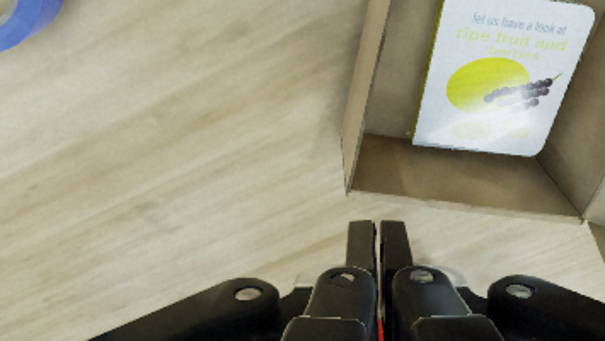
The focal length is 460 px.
1. How long would a straight line from the spot at column 604, row 164 to the spot at column 57, row 193 be? [centimeters]
About 35.3 cm
2. Based on this photo, what's the distance between the spot at column 9, row 57 and the spot at column 58, row 246? [centimeters]
About 14.6 cm
3. please estimate depth for the spot at column 9, row 57
[centimeters]
About 28.7 cm
4. Who is nearer to the camera, the spot at column 172, row 36 or the spot at column 305, row 338?
The spot at column 305, row 338
5. camera to the spot at column 604, row 164 distance pls
[centimeters]
About 24.1 cm
6. camera to the spot at column 57, row 193 longer than camera to the spot at column 350, row 193? Answer yes or no.
Yes
7. The spot at column 58, row 246 closer than 30 cm to the lens? Answer yes or no.
No
